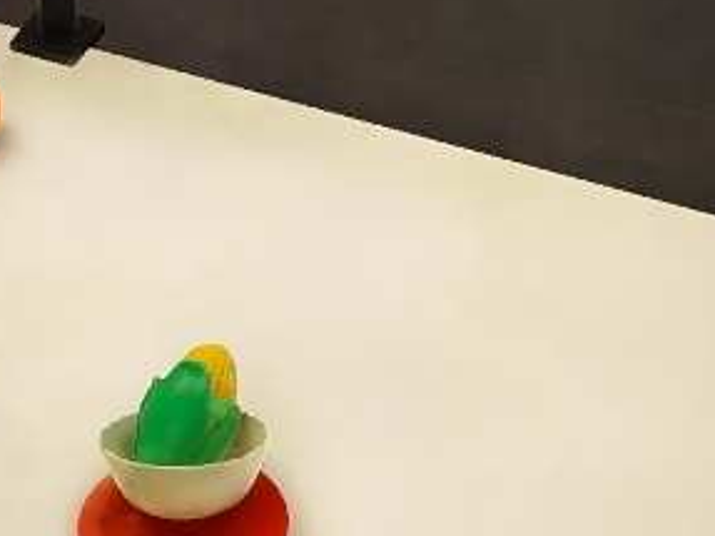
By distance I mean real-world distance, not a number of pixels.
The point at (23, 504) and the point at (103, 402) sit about 8 centimeters from each other.
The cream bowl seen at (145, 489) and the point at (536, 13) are 90 centimeters apart.
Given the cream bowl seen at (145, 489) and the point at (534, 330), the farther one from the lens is the point at (534, 330).
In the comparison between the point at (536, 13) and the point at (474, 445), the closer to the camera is the point at (474, 445).
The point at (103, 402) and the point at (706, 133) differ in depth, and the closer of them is the point at (103, 402).
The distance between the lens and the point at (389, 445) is 101 centimeters.
